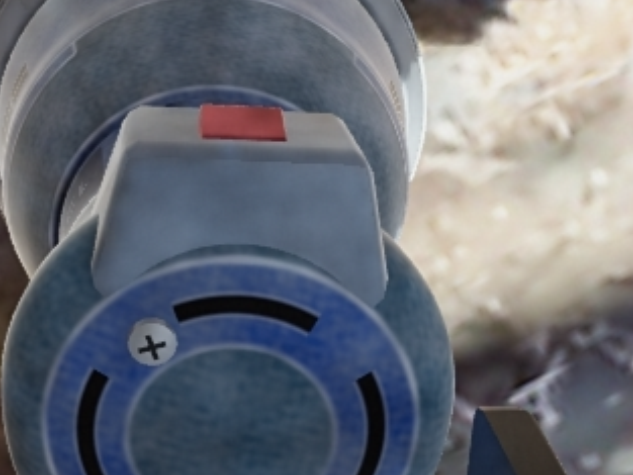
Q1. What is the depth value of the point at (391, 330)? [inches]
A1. Around 6.3 inches.

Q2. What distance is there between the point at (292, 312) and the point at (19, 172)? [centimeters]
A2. I get 9.7 centimeters.

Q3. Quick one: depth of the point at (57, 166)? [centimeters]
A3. Looks like 21.4 centimeters.

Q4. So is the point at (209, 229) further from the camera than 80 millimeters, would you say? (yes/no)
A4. Yes

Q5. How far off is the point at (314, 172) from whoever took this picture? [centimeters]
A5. About 15.0 centimeters.

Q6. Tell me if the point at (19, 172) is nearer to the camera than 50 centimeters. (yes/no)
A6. Yes

